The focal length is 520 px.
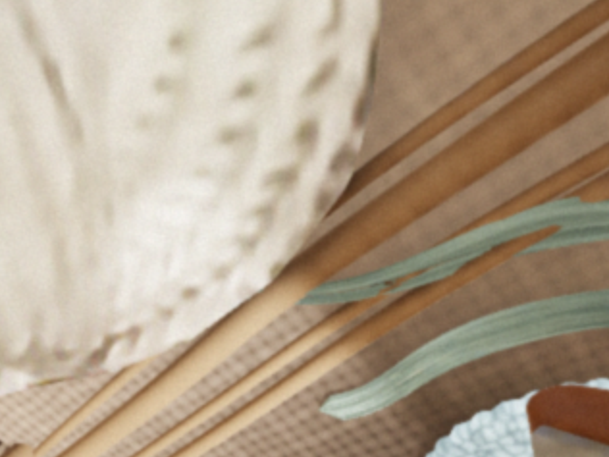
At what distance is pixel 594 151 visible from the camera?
0.532ft

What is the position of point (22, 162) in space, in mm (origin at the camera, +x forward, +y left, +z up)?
(205, 100, 19)

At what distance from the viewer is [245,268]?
0.195 metres

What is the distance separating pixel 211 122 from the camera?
178 mm

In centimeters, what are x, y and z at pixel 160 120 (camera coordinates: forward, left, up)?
(18.3, 4.5, 3.1)

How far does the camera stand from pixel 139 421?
10.54 inches

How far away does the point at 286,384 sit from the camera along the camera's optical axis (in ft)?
0.768

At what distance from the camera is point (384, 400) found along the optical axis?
224mm

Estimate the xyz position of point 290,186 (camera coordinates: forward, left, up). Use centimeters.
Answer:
(17.7, 0.3, 1.0)

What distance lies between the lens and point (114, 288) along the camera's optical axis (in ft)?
0.704

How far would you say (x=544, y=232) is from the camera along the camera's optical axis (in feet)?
0.565

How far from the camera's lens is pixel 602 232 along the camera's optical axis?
16.8 cm
